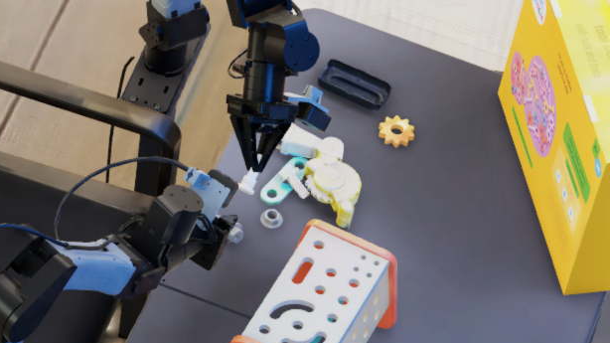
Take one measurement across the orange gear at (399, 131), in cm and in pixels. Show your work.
Real size ≈ 5.1 cm
Edge pixels: (379, 131), (413, 131)
Size in the image = 413 − 379 = 34 px
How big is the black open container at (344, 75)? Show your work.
Real size ≈ 10.9 cm
Edge pixels: (324, 71), (387, 99)
Size in the image = √((387 − 324)² + (99 − 71)²) = 69 px
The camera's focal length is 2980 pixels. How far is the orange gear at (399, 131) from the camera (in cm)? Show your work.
Distance = focal length × real size ÷ size in the image = 2980 × 5.1 ÷ 34 = 447.0 cm
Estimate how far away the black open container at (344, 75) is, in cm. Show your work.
Distance = focal length × real size ÷ size in the image = 2980 × 10.9 ÷ 69 = 470.8 cm
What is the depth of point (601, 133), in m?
4.134
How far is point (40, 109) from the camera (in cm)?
535.7
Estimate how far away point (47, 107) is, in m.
5.362
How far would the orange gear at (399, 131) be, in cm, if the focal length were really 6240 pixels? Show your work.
Distance = focal length × real size ÷ size in the image = 6240 × 5.1 ÷ 34 = 936.0 cm
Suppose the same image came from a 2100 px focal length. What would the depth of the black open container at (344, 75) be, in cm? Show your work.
Distance = focal length × real size ÷ size in the image = 2100 × 10.9 ÷ 69 = 331.7 cm
